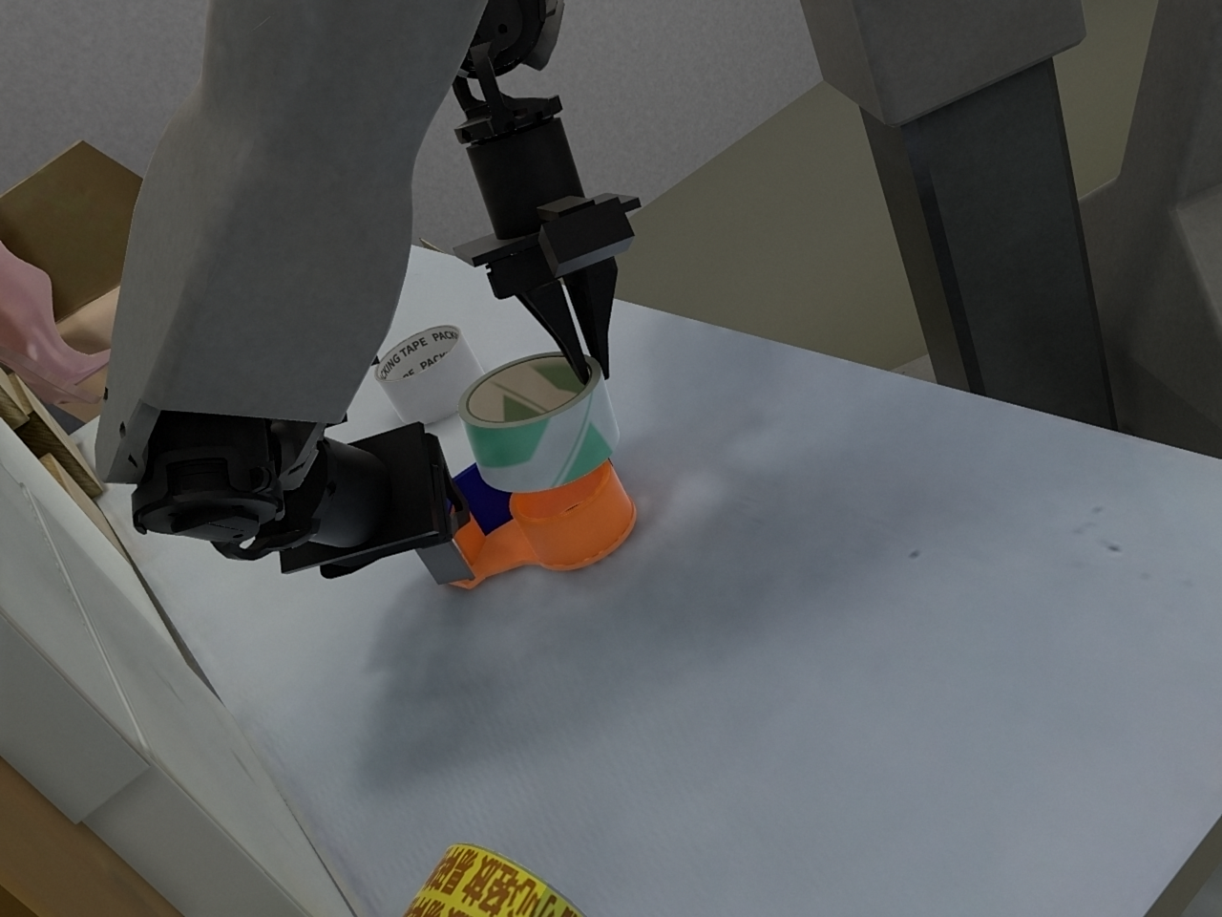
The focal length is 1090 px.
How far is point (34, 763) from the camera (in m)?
0.329
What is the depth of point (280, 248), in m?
0.429
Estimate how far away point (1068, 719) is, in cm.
46.4
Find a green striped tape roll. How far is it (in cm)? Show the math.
Location: (535, 411)
Edge pixels: (469, 445), (609, 399)
Size in pixels = √((609 - 469)² + (445 - 399)²) = 147 px
Physical size ≈ 8.9 cm
Depth = focal length × physical size / size in pixels = 1090 × 8.9 / 147 = 66.0 cm
